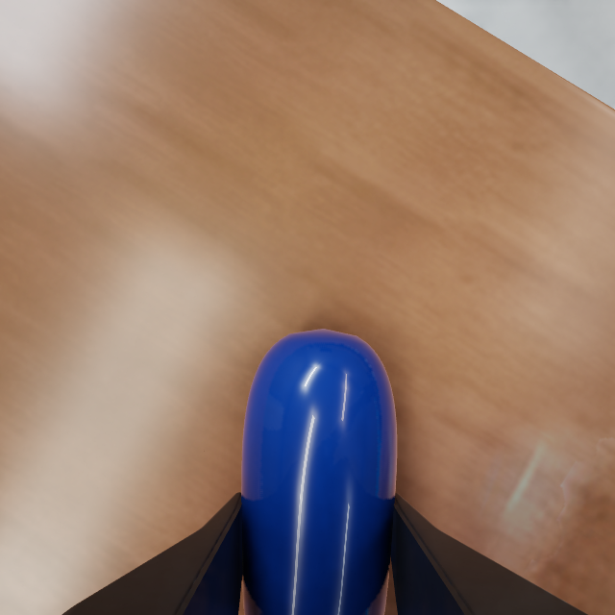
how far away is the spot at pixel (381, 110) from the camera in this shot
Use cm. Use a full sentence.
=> The spot at pixel (381, 110) sits 17.7 centimeters from the camera.
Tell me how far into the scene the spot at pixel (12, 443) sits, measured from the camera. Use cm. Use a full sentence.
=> Along the camera's viewing axis, the spot at pixel (12, 443) is 16.9 centimeters out.
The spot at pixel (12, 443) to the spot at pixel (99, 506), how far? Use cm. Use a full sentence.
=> The distance separating the spot at pixel (12, 443) and the spot at pixel (99, 506) is roughly 3.3 centimeters.
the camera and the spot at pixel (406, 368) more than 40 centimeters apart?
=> No.
